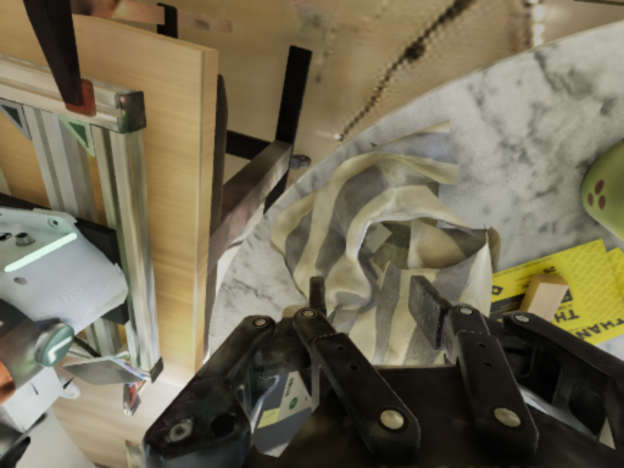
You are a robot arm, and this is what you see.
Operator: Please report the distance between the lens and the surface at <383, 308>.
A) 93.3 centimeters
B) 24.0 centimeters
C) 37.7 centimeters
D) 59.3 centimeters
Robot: B) 24.0 centimeters
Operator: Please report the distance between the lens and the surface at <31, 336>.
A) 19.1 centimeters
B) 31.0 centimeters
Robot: B) 31.0 centimeters
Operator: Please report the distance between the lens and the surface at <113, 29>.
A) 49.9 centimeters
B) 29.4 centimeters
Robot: B) 29.4 centimeters
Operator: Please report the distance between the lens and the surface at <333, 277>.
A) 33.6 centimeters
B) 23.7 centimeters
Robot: B) 23.7 centimeters
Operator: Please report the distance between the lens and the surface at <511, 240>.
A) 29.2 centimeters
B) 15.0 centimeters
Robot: A) 29.2 centimeters
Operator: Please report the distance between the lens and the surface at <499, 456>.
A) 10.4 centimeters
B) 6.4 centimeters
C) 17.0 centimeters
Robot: B) 6.4 centimeters
